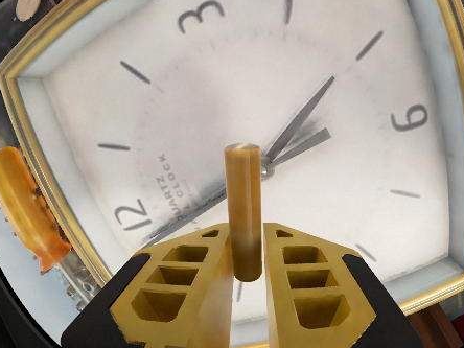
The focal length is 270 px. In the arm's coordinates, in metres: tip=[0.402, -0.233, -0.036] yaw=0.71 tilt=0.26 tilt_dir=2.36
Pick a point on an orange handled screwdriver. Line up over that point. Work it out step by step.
Orange handled screwdriver: pixel (24, 211)
Going straight down, the gripper lands at: (251, 201)
Error right in the picture ≈ -0.149 m
Error up in the picture ≈ -0.004 m
Picture right, in the arm's axes = (cos(yaw), sin(yaw)) = (cos(0.71), sin(0.71)) = (0.758, 0.652)
Picture up, in the arm's axes = (-sin(yaw), cos(yaw)) = (-0.652, 0.758)
Move = error right × picture right + error up × picture up = -0.149 × (0.758, 0.652) + (-0.004) × (-0.652, 0.758) = (-0.110, -0.100) m
Goal = tip + move = (0.402, -0.233) + (-0.110, -0.100) = (0.292, -0.333) m
Length of the move = √((-0.110)² + (-0.100)²) = 0.149 m
Lined up to begin with (within 0.02 m)? 0.149 ≥ 0.02, so no
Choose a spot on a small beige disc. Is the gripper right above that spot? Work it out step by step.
Small beige disc: pixel (28, 6)
Going straight down, the gripper lands at: (251, 201)
Error right in the picture ≈ -0.163 m
Error up in the picture ≈ 0.142 m
Picture right, in the arm's axes = (cos(yaw), sin(yaw)) = (cos(0.71), sin(0.71)) = (0.758, 0.652)
Picture up, in the arm's axes = (-sin(yaw), cos(yaw)) = (-0.652, 0.758)
Move = error right × picture right + error up × picture up = -0.163 × (0.758, 0.652) + 0.142 × (-0.652, 0.758) = (-0.216, 0.001) m
Goal = tip + move = (0.402, -0.233) + (-0.216, 0.001) = (0.186, -0.232) m
Length of the move = √((-0.216)² + 0.001²) = 0.216 m
Lined up (within 0.02 m)? 0.216 ≥ 0.02, so no
